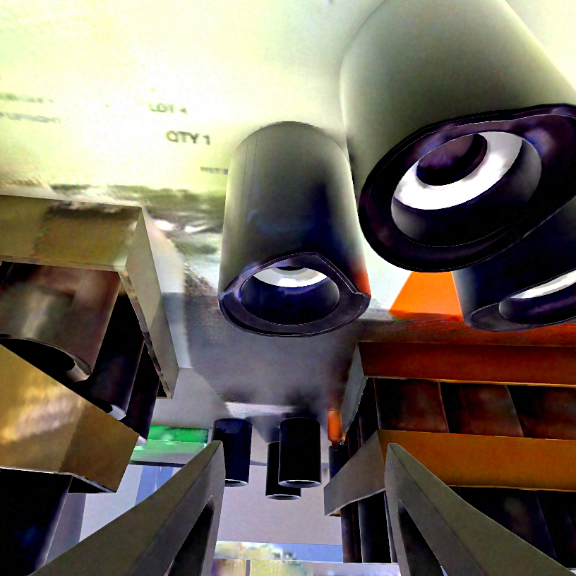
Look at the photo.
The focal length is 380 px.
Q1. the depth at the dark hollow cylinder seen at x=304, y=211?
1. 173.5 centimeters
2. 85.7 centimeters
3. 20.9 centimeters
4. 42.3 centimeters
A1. 3.

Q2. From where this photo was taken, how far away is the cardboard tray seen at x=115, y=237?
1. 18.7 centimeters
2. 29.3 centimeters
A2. 2.

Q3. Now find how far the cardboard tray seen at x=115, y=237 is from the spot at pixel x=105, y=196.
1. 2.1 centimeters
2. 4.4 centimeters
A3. 2.

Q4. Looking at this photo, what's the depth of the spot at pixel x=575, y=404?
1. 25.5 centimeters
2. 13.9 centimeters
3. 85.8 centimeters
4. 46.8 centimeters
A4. 4.

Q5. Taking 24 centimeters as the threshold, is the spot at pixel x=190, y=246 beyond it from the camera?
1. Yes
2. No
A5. 1.

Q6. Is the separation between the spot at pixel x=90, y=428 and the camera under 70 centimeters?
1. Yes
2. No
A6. 1.

